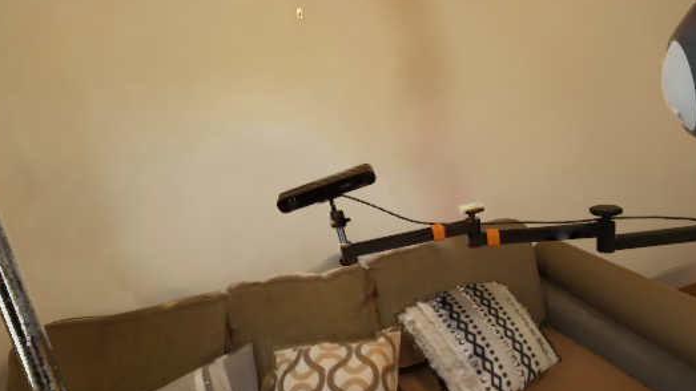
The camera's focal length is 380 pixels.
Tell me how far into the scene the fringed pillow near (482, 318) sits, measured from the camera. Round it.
1.3 metres
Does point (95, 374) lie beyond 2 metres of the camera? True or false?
False
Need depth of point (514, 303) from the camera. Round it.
1.4 metres
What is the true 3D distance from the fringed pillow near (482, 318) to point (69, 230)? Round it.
1.6 metres
